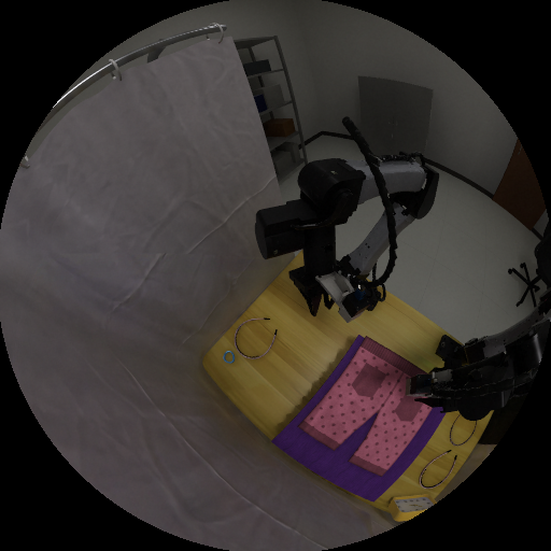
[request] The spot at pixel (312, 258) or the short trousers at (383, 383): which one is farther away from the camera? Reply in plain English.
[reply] From the camera's viewpoint, the farther of the spot at pixel (312, 258) and the short trousers at (383, 383) is the short trousers at (383, 383).
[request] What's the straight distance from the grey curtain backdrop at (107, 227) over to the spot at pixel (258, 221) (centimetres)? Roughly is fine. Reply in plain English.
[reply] From the grey curtain backdrop at (107, 227) to the spot at pixel (258, 221) it is 23 cm.
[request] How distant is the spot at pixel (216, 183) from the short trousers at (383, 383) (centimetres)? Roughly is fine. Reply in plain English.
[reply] The distance of the short trousers at (383, 383) from the spot at pixel (216, 183) is about 58 cm.
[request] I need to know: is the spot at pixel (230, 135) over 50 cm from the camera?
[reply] No.
